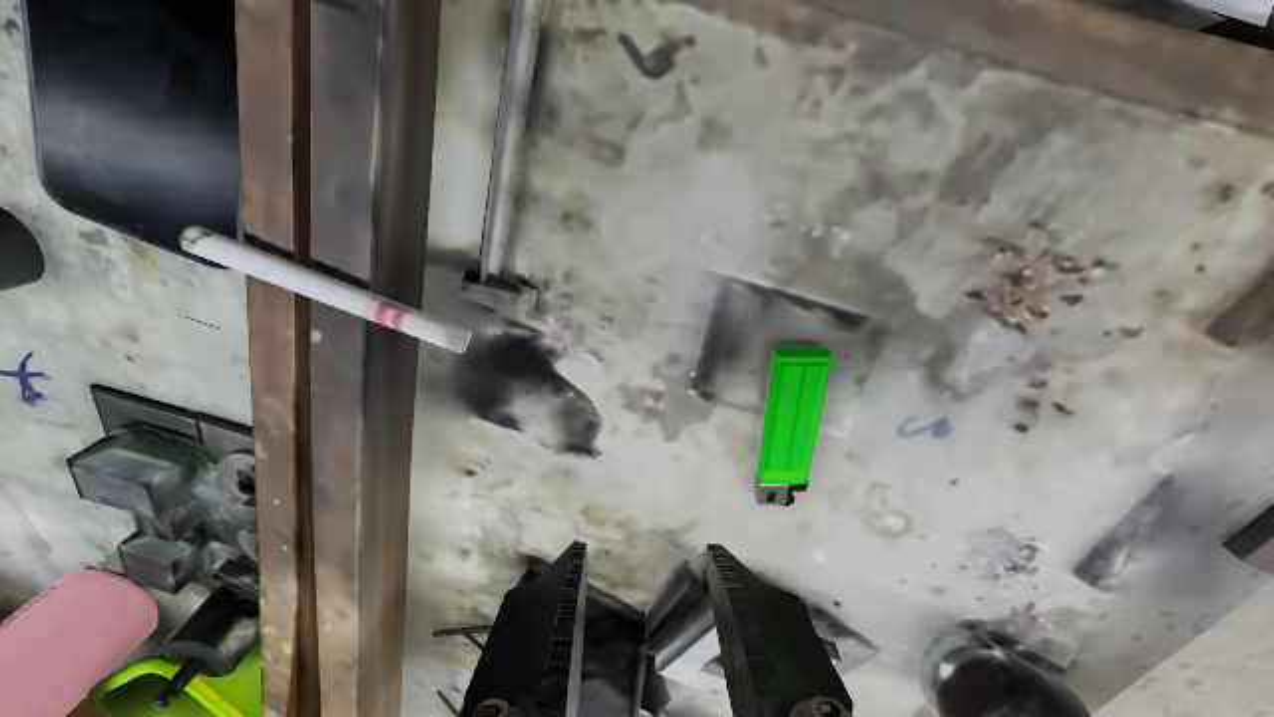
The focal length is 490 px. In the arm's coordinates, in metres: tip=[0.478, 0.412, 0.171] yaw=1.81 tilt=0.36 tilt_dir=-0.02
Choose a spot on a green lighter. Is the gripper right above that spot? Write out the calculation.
Green lighter: at (795, 437)
Going straight down, the gripper lands at: (664, 381)
Gap right in the picture: about 0.057 m
Gap up in the picture: about -0.021 m
Picture right, in the arm's axes = (cos(yaw), sin(yaw)) = (cos(1.81), sin(1.81)) = (-0.237, 0.972)
Picture up, in the arm's axes = (-sin(yaw), cos(yaw)) = (-0.972, -0.237)
Move = gap right * picture right + gap up * picture up = 0.057 * (-0.237, 0.972) + (-0.021) * (-0.972, -0.237) = (0.007, 0.060) m
Goal = tip + move = (0.478, 0.412) + (0.007, 0.060) = (0.485, 0.472) m
Length of the move = sqrt(0.007^2 + 0.060^2) = 0.060 m
Lined up (within 0.02 m)? 0.060 >= 0.02, so no
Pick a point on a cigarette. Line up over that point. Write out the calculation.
Cigarette: at (219, 245)
Going straight down, the gripper lands at: (664, 381)
Gap right in the picture: about -0.130 m
Gap up in the picture: about 0.069 m
Picture right, in the arm's axes = (cos(yaw), sin(yaw)) = (cos(1.81), sin(1.81)) = (-0.237, 0.972)
Picture up, in the arm's axes = (-sin(yaw), cos(yaw)) = (-0.972, -0.237)
Move = gap right * picture right + gap up * picture up = -0.130 * (-0.237, 0.972) + 0.069 * (-0.972, -0.237) = (-0.036, -0.143) m
Goal = tip + move = (0.478, 0.412) + (-0.036, -0.143) = (0.442, 0.269) m
Length of the move = sqrt((-0.036)^2 + (-0.143)^2) = 0.147 m
Lined up before the move (within 0.02 m)? 0.147 >= 0.02, so no
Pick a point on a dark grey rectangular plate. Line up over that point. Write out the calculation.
Dark grey rectangular plate: at (186, 510)
Going straight down, the gripper lands at: (664, 381)
Gap right in the picture: about -0.247 m
Gap up in the picture: about -0.084 m
Picture right, in the arm's axes = (cos(yaw), sin(yaw)) = (cos(1.81), sin(1.81)) = (-0.237, 0.972)
Picture up, in the arm's axes = (-sin(yaw), cos(yaw)) = (-0.972, -0.237)
Move = gap right * picture right + gap up * picture up = -0.247 * (-0.237, 0.972) + (-0.084) * (-0.972, -0.237) = (0.140, -0.220) m
Goal = tip + move = (0.478, 0.412) + (0.140, -0.220) = (0.618, 0.192) m
Length of the move = sqrt(0.140^2 + (-0.220)^2) = 0.261 m
Lined up before the move (within 0.02 m)? 0.261 >= 0.02, so no
